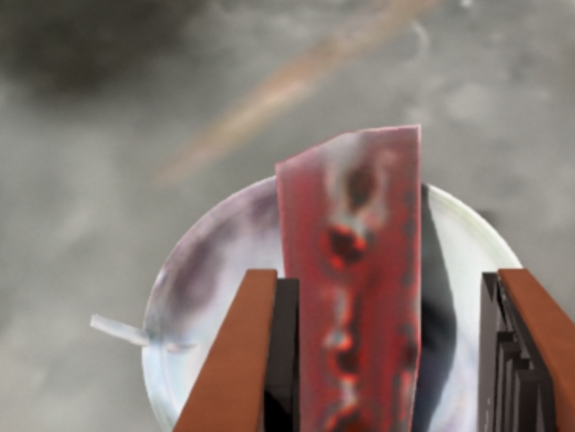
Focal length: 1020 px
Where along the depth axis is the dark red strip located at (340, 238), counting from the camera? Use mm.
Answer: 235
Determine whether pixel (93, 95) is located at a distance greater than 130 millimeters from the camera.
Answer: Yes
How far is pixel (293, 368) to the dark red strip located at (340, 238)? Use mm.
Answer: 125
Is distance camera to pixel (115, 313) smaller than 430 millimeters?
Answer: Yes
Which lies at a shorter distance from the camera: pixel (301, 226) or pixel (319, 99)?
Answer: pixel (301, 226)
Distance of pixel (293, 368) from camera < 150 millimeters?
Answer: Yes
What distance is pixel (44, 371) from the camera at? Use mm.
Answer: 262
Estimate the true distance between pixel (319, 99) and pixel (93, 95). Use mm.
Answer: 68
